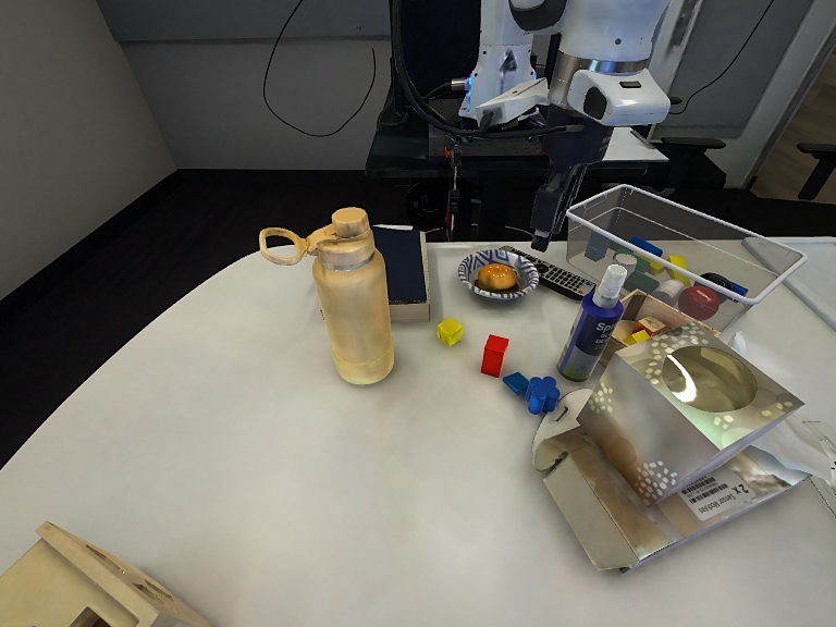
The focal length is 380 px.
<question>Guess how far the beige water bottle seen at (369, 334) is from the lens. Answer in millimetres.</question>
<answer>~502 millimeters.</answer>
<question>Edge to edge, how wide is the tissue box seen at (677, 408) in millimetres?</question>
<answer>~165 millimeters.</answer>
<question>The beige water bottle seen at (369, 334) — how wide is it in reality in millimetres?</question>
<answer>~86 millimeters.</answer>
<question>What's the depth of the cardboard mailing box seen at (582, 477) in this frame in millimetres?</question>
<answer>~409 millimeters.</answer>
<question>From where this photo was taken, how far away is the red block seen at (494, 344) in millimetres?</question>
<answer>~546 millimeters.</answer>
